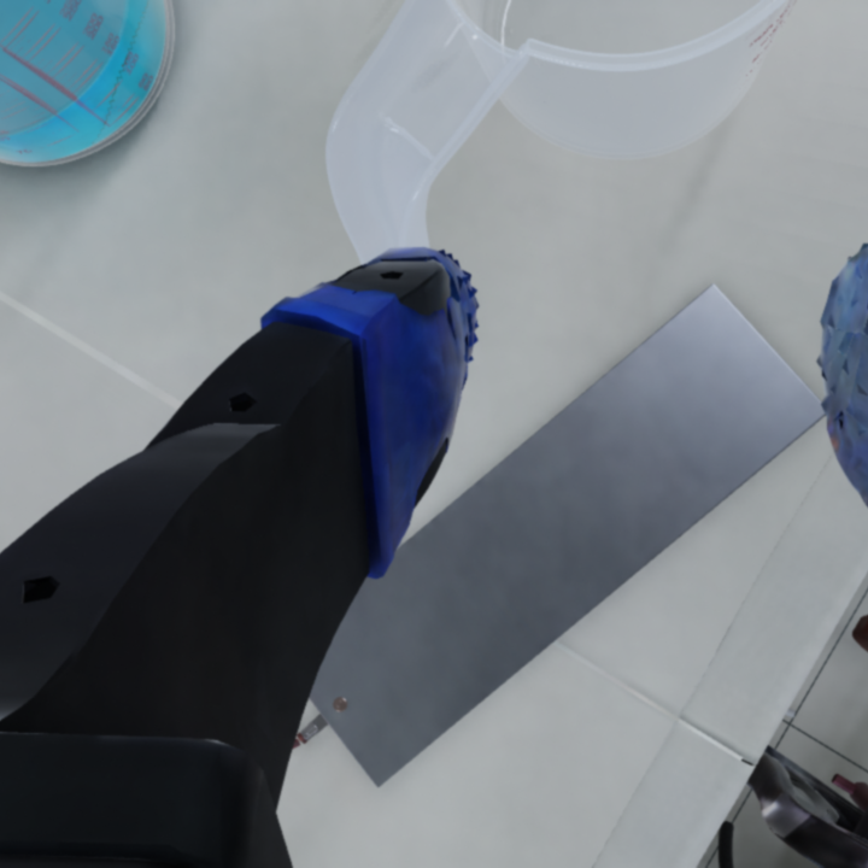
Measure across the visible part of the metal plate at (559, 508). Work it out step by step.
Physical size ≈ 4.4 cm
Opposite edges: (478, 480), (588, 612)
Size in the image = √((588 − 478)² + (612 − 480)²) = 172 px
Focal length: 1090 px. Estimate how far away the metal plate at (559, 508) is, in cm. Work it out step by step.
Distance from the camera = focal length × physical size ÷ size in the image = 1090 × 4.4 ÷ 172 = 27.9 cm
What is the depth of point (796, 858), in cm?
117.3
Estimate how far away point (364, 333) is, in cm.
9.0
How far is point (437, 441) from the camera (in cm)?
10.9
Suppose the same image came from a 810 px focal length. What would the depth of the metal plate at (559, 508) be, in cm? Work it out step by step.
Distance from the camera = focal length × physical size ÷ size in the image = 810 × 4.4 ÷ 172 = 20.7 cm
